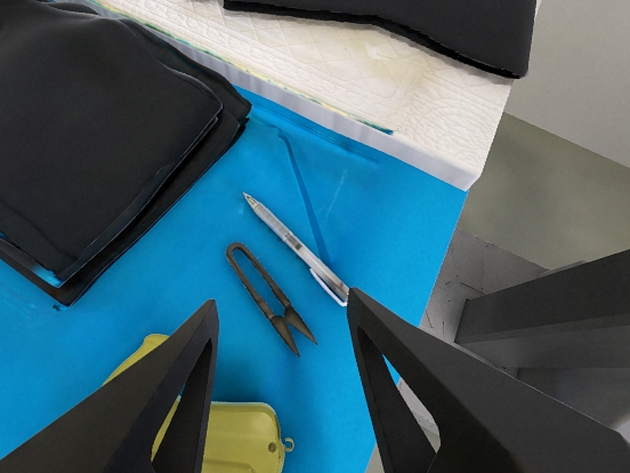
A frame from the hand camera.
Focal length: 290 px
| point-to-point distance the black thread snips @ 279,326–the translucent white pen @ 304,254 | 0.061 m |
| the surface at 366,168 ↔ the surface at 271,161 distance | 0.096 m |
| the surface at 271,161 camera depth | 0.287 m |
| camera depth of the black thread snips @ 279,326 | 0.219 m |
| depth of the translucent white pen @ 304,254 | 0.242 m |
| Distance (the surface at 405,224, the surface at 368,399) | 0.202 m |
